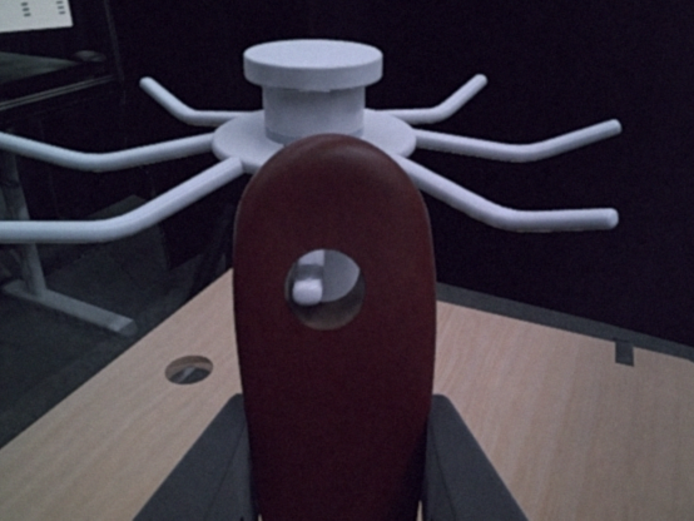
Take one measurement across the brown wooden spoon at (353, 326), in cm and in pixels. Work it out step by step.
Actual size ≈ 2.4 cm
Edges: (234, 326), (436, 326)
Size in pixels = 436 - 234 = 202 px
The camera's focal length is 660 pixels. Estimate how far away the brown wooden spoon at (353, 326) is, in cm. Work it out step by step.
Depth = focal length × actual size / size in pixels = 660 × 2.4 / 202 = 7.8 cm
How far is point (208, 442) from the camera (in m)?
0.074
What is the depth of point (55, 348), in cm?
177.3
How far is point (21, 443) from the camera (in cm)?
61.3
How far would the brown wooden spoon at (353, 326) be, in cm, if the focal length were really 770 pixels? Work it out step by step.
Depth = focal length × actual size / size in pixels = 770 × 2.4 / 202 = 9.1 cm
